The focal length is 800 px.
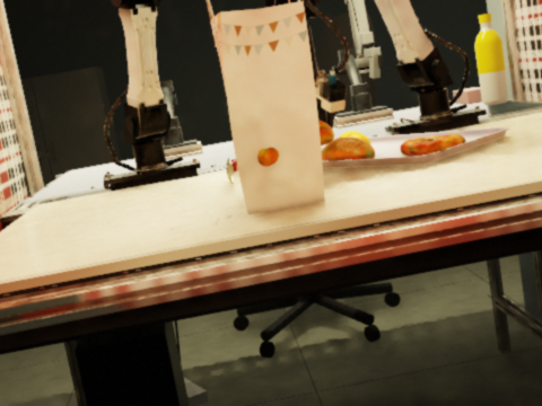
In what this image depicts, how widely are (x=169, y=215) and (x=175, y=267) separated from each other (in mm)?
262

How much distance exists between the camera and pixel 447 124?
5.570 ft

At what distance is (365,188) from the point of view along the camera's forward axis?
1129 mm

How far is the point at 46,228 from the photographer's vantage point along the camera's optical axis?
4.207 feet

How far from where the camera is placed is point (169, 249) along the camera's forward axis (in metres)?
0.943

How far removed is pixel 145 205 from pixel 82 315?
1.548 ft

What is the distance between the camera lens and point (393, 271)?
3.225ft

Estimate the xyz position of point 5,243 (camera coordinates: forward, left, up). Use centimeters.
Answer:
(120.8, 40.1, -6.0)

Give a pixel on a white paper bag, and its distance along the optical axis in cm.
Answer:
(265,102), 104.8 cm

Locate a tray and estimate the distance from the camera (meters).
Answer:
[385, 143], 1.596 meters

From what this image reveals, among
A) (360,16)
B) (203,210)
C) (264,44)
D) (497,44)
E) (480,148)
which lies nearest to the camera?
(264,44)

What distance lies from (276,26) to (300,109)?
113mm

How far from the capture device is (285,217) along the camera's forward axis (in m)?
1.020

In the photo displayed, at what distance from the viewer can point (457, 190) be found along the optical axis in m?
0.998

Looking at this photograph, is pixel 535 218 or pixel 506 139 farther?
pixel 506 139

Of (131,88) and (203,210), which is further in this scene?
(131,88)

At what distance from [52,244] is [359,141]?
538 millimetres

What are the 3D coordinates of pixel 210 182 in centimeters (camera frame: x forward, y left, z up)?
(150.8, 11.3, 3.9)

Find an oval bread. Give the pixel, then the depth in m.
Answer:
(352,150), 1.349 m

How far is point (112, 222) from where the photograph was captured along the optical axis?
48.39 inches
